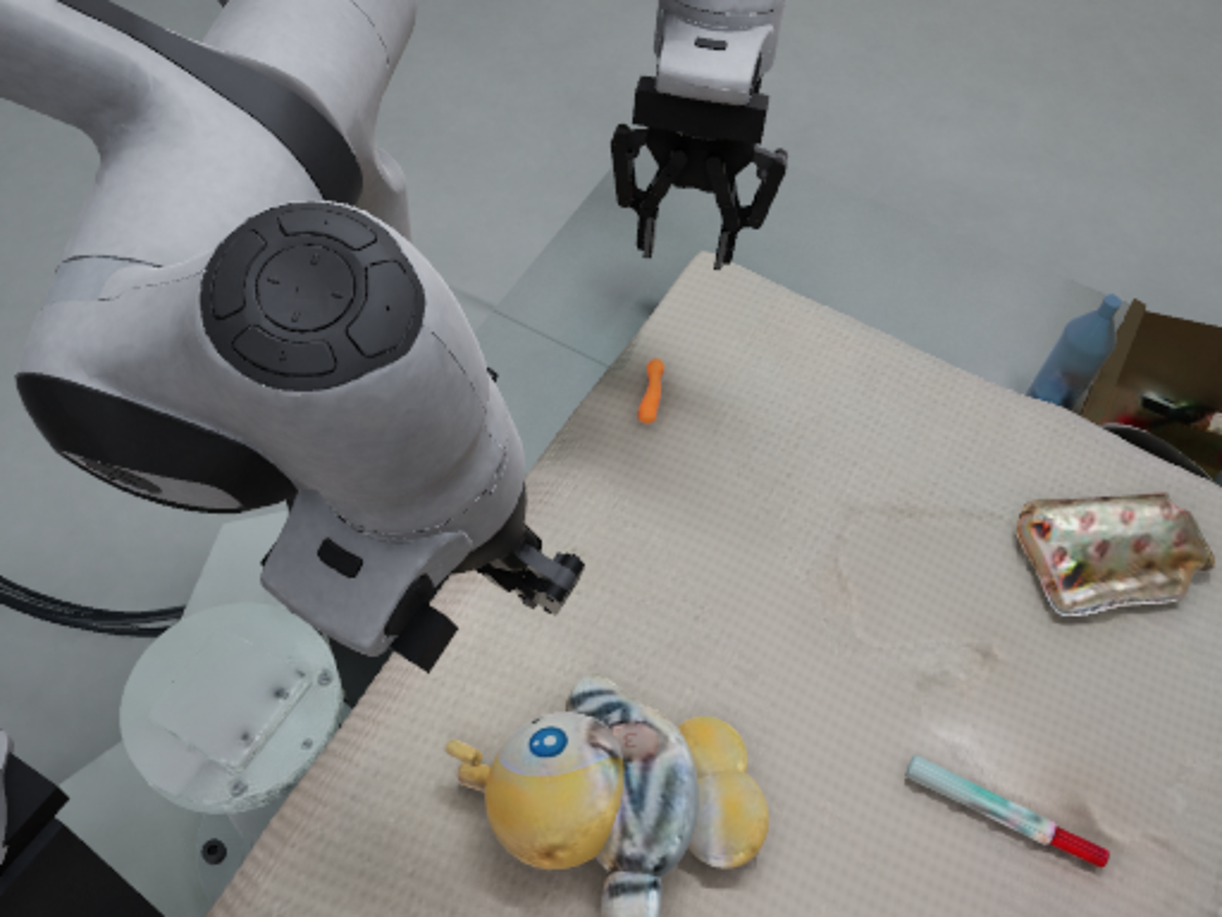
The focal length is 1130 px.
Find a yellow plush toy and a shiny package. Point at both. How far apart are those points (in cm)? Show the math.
Yellow plush toy: at (571, 782), depth: about 74.1 cm
Shiny package: at (1149, 545), depth: about 96.4 cm
Gap across the image: about 50.4 cm
Depth gap = 96.4 - 74.1 = 22.3 cm
Distance = sqrt(gap across the image^2 + depth gap^2) = sqrt(50.4^2 + 22.3^2) = 55.1 cm
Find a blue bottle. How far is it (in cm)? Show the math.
Pixel: (1084, 337)
Opposite edges: (1057, 337), (1102, 365)
Size in the image = sqrt((1102 - 1057)^2 + (365 - 337)^2) = 53 px
True size: about 8.3 cm
Depth = focal length * true size / size in the image = 1130 * 8.3 / 53 = 177.0 cm
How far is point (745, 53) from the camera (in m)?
0.753
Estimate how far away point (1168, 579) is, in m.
0.948
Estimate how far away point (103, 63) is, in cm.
41.8
